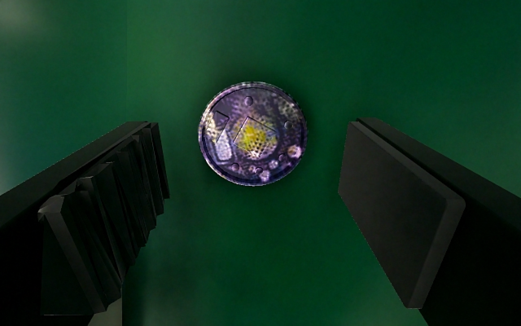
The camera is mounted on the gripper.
> From this photo, how wide is the round purple disc?
About 0.043 m.
> For this image, determine the depth of the round purple disc.
About 0.100 m.
